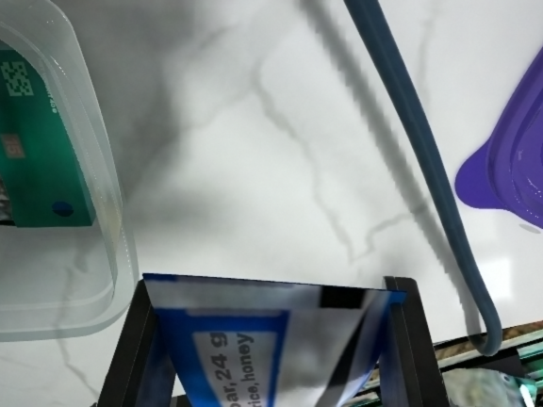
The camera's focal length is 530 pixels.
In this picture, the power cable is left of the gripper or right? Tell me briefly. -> Looks like right.
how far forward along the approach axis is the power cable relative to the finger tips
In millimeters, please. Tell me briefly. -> Something like 74 mm.
